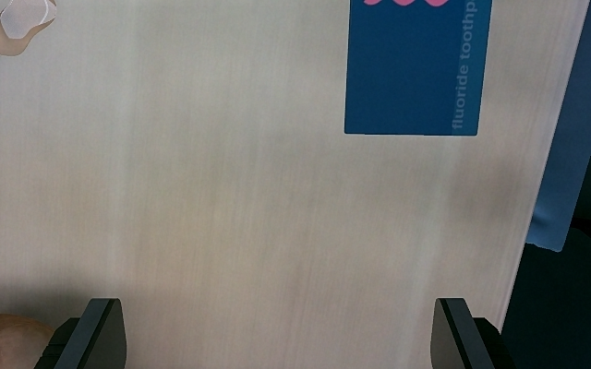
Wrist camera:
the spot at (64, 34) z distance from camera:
33.9 cm
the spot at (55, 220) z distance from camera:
37.0 cm
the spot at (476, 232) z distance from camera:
37.3 cm
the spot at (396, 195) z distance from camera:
36.6 cm
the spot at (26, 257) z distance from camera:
37.7 cm
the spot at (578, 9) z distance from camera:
33.6 cm
